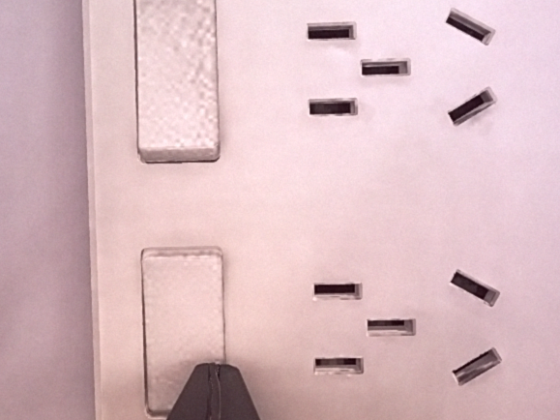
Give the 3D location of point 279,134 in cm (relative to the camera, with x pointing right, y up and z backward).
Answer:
(0.0, 1.3, -9.9)

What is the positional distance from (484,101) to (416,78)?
0.046 feet

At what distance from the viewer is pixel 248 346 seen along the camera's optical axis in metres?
0.10

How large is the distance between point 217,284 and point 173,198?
0.053ft

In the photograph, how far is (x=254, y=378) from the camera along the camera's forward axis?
0.10 m

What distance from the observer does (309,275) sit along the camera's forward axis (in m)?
0.10

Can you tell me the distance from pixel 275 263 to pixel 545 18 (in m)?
0.06

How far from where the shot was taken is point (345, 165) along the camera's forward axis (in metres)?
0.10

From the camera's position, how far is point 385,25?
0.327ft

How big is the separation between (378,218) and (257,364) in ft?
0.11

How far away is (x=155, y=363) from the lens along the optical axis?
3.89 inches

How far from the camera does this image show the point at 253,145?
99 mm

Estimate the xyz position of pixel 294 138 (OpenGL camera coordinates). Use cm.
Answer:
(0.2, 1.2, -9.9)

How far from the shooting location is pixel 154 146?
0.09 meters

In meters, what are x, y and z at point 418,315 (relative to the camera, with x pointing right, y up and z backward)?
(0.023, -0.018, -0.104)

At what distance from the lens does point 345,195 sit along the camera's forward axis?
0.10 metres

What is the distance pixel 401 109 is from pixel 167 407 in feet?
0.21
